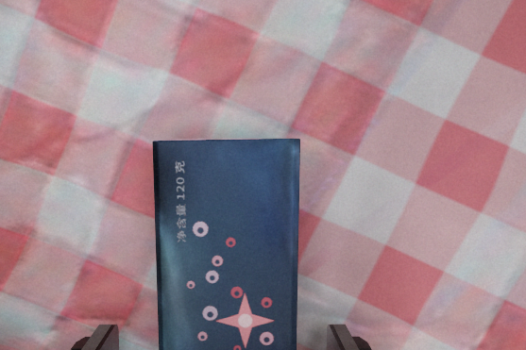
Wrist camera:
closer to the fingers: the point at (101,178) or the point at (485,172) the point at (101,178)
